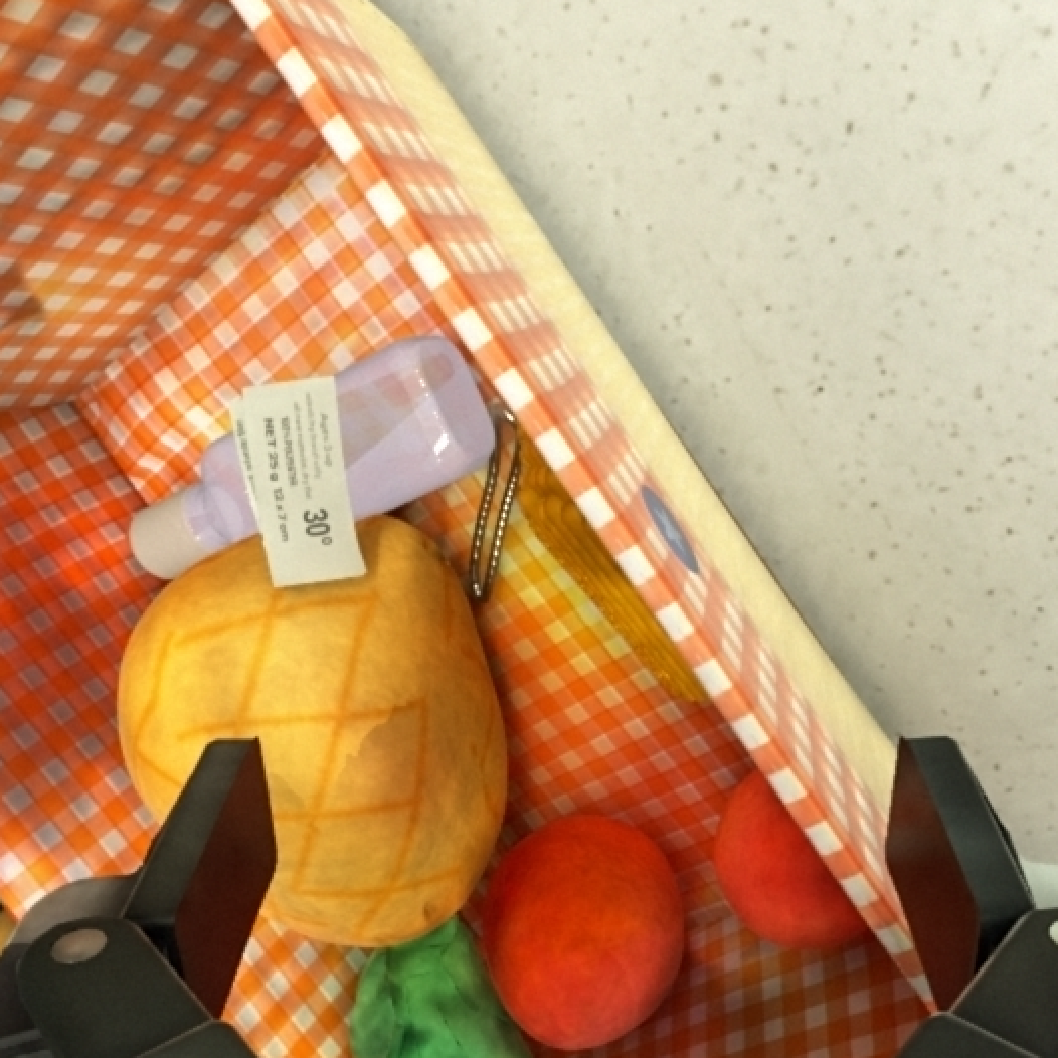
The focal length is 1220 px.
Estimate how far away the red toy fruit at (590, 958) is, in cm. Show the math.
Real size ≈ 5.2 cm
Edge pixels: (556, 820), (611, 1041)
Size in pixels = √((611 - 556)² + (1041 - 820)²) = 228 px
Distance from the camera = focal length · real size / size in pixels = 1220 · 5.2 / 228 = 27.8 cm
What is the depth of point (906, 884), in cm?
16.0
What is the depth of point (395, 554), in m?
0.275
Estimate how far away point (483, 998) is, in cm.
28.8
